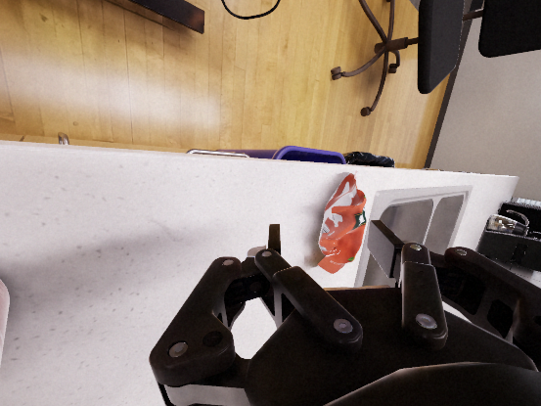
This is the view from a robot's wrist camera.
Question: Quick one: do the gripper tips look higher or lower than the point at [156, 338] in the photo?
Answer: Higher

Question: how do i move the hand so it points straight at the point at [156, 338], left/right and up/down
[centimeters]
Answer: 15.2 centimeters to the left and 12.5 centimeters down

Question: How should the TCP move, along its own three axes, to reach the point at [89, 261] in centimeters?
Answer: 17.3 centimeters to the left, 2.6 centimeters down and 0.9 centimeters forward

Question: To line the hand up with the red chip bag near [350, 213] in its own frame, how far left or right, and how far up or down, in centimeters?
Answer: 5.9 centimeters to the right and 3.5 centimeters down

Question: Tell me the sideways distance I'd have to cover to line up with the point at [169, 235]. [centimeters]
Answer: 12.8 centimeters to the left

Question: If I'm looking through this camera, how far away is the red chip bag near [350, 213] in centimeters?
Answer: Approximately 30.3 centimeters

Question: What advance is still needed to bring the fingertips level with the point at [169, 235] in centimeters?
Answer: Approximately 4.7 centimeters

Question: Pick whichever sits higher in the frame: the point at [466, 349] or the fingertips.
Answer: The fingertips

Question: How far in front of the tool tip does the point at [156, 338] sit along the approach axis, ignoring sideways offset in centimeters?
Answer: Approximately 2.6 centimeters

